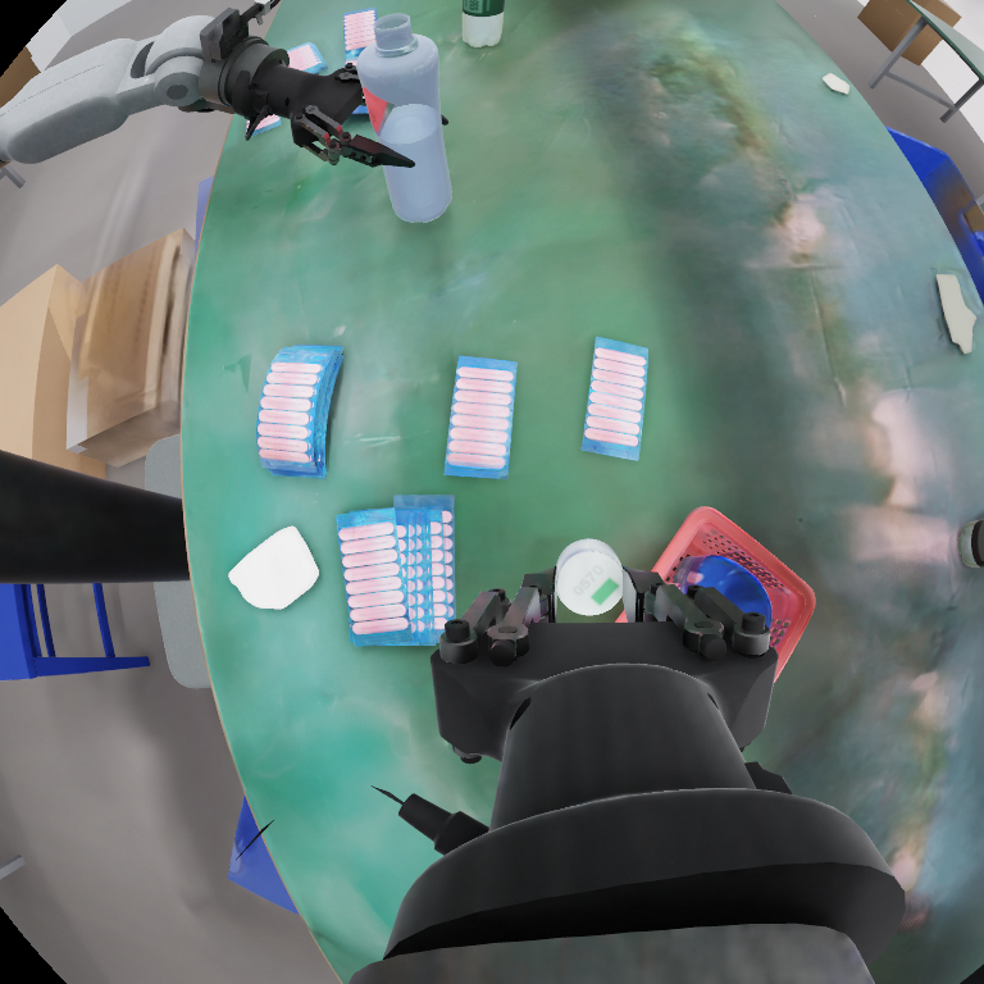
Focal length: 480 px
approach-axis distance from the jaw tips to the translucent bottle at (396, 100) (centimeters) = 6.6
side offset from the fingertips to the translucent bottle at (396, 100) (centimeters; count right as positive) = -13.5
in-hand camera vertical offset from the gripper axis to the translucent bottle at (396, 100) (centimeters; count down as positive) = -32.3
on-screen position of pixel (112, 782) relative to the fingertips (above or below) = below
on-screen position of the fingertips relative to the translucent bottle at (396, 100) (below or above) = below
